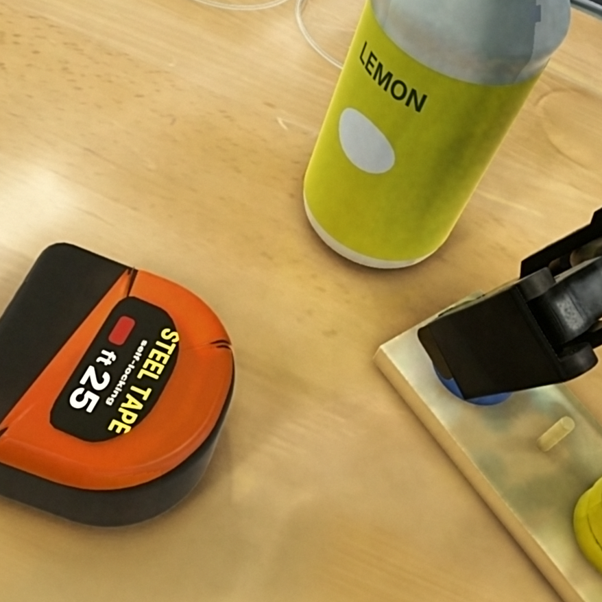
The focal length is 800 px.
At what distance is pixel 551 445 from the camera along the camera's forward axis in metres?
0.300

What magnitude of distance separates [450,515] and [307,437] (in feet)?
0.198

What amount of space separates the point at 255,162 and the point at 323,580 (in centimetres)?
19.0

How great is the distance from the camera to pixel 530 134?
0.425m

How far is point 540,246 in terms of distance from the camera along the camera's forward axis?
1.251 ft

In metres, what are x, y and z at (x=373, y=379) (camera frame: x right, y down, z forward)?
(0.029, 0.031, 0.320)

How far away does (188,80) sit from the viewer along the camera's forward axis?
390mm

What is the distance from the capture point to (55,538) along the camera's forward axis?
26.0cm

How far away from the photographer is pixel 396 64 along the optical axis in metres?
0.267

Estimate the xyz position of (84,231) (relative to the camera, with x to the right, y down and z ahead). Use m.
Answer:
(-0.088, -0.028, 0.328)

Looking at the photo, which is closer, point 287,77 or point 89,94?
point 89,94

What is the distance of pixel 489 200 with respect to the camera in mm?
391

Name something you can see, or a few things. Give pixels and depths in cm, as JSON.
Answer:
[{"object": "spray bottle", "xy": [406, 77], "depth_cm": 26.7}]

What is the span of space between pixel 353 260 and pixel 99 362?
0.137m

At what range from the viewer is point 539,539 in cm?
28.5

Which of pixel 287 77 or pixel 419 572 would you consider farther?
pixel 287 77

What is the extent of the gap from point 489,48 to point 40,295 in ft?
0.527

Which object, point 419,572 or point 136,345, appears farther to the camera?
point 419,572
